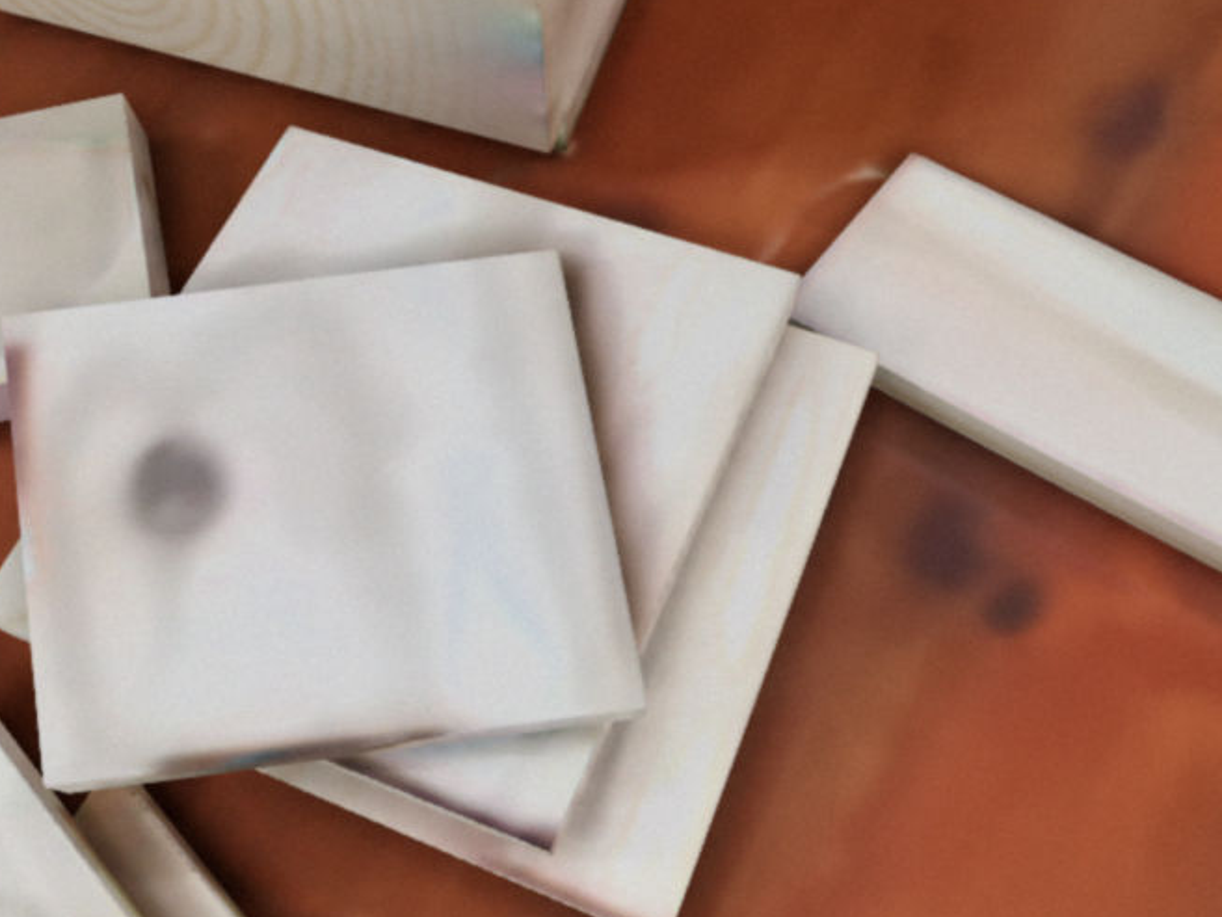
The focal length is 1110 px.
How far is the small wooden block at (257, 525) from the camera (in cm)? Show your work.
Real size ≈ 9.8 cm
Endpoints: (22, 556), (602, 480)
Size in the image = √((602 − 22)² + (556 − 480)²) = 585 px
Depth = focal length × real size ÷ size in the image = 1110 × 9.8 ÷ 585 = 18.6 cm
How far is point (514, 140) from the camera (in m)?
0.242
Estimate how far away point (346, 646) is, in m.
0.176
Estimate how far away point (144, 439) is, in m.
0.192
